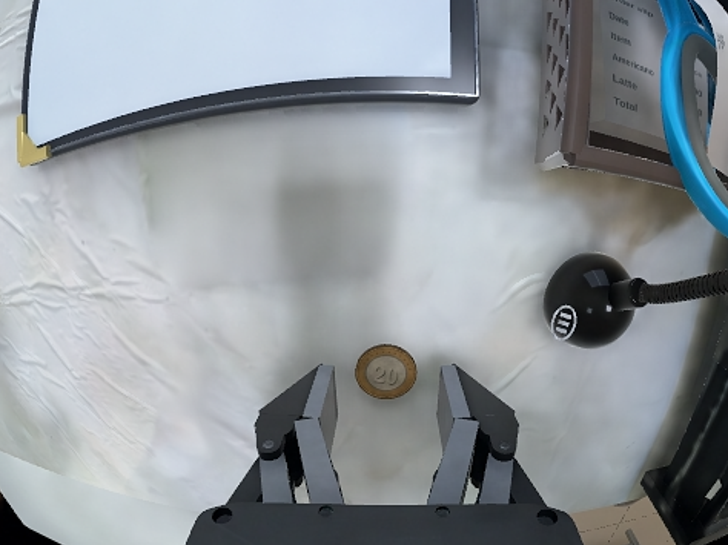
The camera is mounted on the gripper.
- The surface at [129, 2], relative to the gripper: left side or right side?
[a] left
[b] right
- [a] left
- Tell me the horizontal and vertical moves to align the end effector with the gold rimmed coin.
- 0.2 inches right; 0.1 inches up
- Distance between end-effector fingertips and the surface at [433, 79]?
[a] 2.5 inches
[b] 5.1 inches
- [b] 5.1 inches
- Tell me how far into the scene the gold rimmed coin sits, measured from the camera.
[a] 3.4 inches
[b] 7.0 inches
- [b] 7.0 inches
